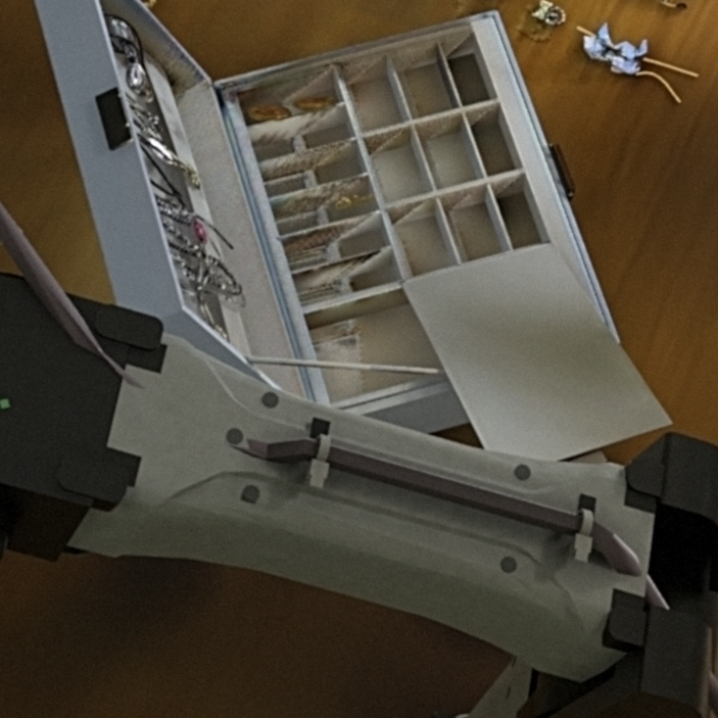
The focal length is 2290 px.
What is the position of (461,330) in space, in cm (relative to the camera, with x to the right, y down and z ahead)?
(5.5, -1.5, 123.5)

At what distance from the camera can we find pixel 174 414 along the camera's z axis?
704 mm

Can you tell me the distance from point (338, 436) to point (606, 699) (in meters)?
0.123

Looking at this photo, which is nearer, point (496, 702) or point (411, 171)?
point (496, 702)

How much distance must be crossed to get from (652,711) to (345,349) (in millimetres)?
562

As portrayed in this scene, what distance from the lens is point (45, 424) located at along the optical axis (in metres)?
0.689

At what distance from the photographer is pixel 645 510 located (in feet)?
2.432

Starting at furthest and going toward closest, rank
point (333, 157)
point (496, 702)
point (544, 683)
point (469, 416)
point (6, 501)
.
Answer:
point (333, 157)
point (469, 416)
point (496, 702)
point (544, 683)
point (6, 501)

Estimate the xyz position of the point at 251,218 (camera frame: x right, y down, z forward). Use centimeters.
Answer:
(-6.0, -7.9, 127.8)

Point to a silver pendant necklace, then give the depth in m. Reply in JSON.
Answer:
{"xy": [127, 47], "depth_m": 1.224}

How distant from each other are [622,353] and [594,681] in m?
0.446

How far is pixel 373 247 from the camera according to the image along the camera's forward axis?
1.298 m

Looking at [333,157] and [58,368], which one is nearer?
[58,368]

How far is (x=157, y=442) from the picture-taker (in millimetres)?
699

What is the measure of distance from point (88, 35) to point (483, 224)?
0.892ft

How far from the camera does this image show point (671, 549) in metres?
0.804

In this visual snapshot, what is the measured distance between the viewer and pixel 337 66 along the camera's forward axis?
1326 mm

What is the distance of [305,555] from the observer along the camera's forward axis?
0.720 m
